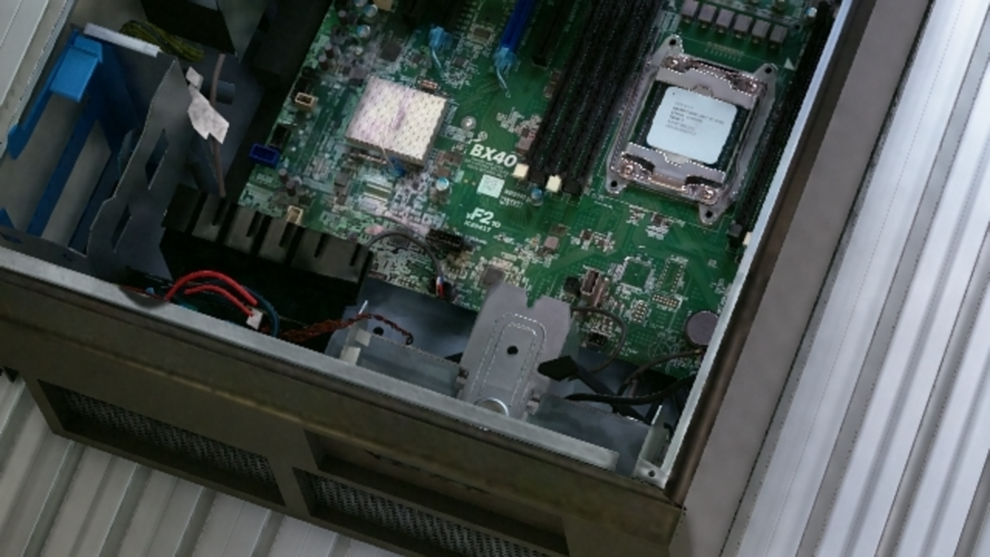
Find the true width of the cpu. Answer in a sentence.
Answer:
I'd estimate 0.04 metres.
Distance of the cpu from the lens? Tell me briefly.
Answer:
2.09 metres or so.
